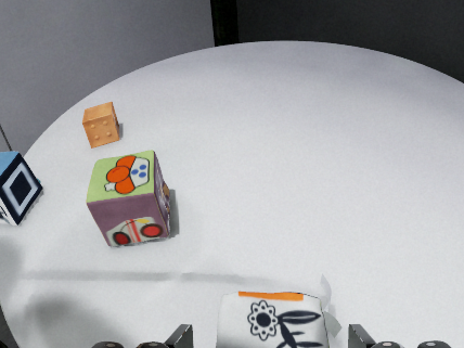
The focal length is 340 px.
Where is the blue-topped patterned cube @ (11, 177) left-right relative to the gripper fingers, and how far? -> 360 millimetres to the left
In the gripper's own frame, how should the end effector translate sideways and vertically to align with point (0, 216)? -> 386 millimetres to the left, 64 millimetres up
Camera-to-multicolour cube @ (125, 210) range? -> about 326 millimetres
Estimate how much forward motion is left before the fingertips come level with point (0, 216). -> about 183 millimetres
